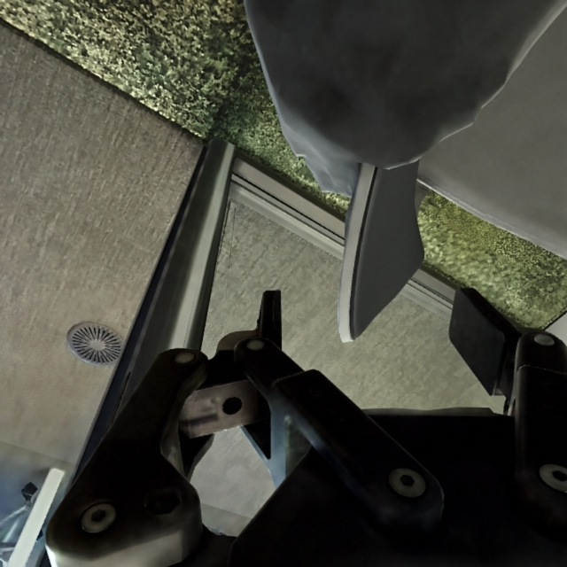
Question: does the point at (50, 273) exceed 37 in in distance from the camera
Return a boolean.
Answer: true

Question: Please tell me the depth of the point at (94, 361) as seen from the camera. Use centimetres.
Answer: Estimated at 175.6 cm.

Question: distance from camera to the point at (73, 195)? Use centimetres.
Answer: 137.0 cm from the camera.

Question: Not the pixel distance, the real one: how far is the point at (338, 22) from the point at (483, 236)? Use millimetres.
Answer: About 1511 mm.

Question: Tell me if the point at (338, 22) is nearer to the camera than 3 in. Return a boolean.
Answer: false

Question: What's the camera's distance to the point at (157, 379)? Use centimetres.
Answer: About 10.7 cm from the camera.

